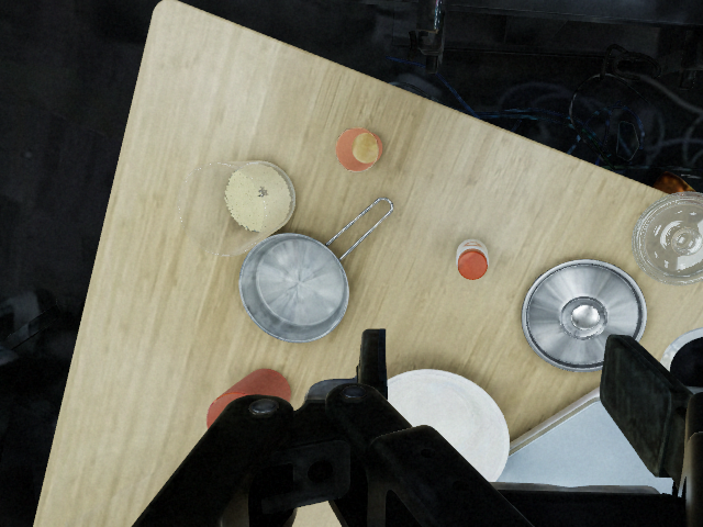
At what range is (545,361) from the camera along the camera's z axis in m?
0.571

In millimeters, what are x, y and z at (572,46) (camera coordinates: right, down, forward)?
(449, -440, 1095)

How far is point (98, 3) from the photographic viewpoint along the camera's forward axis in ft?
4.430

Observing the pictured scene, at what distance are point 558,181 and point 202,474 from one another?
19.79 inches

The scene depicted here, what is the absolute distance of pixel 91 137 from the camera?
1.439 metres

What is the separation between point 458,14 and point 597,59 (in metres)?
0.312

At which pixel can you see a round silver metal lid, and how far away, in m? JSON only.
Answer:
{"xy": [558, 299], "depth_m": 0.543}

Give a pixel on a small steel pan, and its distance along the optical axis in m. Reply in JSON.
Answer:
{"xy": [302, 269], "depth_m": 0.602}

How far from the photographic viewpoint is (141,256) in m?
0.642

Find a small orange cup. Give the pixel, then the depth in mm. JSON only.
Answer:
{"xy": [343, 147], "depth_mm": 530}

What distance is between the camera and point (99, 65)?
4.551 feet

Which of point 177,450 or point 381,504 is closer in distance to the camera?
point 381,504

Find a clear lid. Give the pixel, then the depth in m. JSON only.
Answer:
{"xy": [673, 236], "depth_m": 0.491}

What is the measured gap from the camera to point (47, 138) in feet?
4.810

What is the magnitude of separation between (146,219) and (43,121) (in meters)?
1.052

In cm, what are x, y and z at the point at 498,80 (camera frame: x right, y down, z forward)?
(32.4, -40.3, 119.8)

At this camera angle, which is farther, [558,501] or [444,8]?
[444,8]

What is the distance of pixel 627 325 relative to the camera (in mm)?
538

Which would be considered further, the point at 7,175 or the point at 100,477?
the point at 7,175

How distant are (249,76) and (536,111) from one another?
796mm

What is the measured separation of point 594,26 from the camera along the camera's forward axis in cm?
107.8

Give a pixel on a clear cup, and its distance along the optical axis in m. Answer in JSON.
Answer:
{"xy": [211, 231], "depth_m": 0.544}
